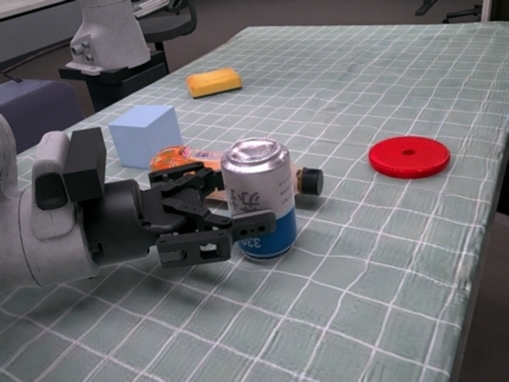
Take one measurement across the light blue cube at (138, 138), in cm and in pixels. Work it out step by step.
Physical size ≈ 9.5 cm
Opposite edges: (115, 147), (178, 125)
Size in pixels = √((178 - 115)² + (147 - 125)²) = 67 px
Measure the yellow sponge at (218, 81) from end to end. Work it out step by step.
Physical size ≈ 10.2 cm
Opposite edges: (188, 88), (240, 77)
Size in pixels = √((240 - 188)² + (88 - 77)²) = 53 px
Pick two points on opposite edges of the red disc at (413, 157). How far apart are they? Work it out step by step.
Physical size ≈ 9.5 cm
Opposite edges: (368, 157), (449, 157)
Size in pixels = 449 - 368 = 81 px
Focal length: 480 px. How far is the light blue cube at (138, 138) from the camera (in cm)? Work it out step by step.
Depth = focal length · physical size / size in pixels = 480 · 9.5 / 67 = 68.1 cm
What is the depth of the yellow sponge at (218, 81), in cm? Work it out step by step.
Depth = focal length · physical size / size in pixels = 480 · 10.2 / 53 = 92.4 cm
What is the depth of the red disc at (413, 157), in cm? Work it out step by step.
Depth = focal length · physical size / size in pixels = 480 · 9.5 / 81 = 56.3 cm
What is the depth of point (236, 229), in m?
0.41
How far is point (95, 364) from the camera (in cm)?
39.2
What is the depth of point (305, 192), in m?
0.53
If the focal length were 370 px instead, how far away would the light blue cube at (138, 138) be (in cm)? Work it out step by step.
Depth = focal length · physical size / size in pixels = 370 · 9.5 / 67 = 52.5 cm
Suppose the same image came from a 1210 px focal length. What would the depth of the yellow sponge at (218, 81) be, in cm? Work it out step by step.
Depth = focal length · physical size / size in pixels = 1210 · 10.2 / 53 = 232.9 cm
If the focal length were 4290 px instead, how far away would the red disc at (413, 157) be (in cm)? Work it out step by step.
Depth = focal length · physical size / size in pixels = 4290 · 9.5 / 81 = 503.1 cm
